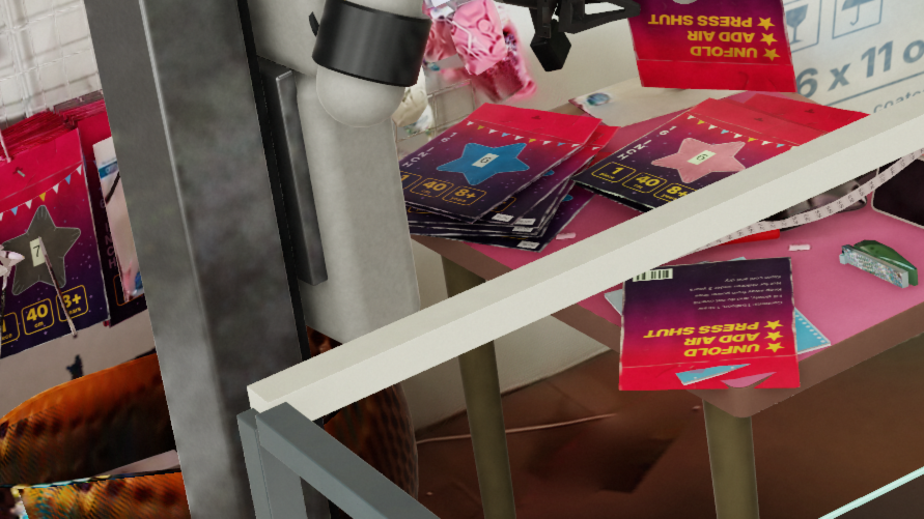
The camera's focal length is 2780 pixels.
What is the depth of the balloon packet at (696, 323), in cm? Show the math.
Physical span ≈ 17.4 cm
Edges: (621, 325), (795, 322)
Apparent span = √((795 - 621)² + (325 - 322)²) = 174 px
Depth = focal length · physical span / apparent span = 2780 · 17.4 / 174 = 278.0 cm
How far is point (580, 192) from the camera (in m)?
3.054
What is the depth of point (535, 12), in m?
2.972
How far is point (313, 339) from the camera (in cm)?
342.5
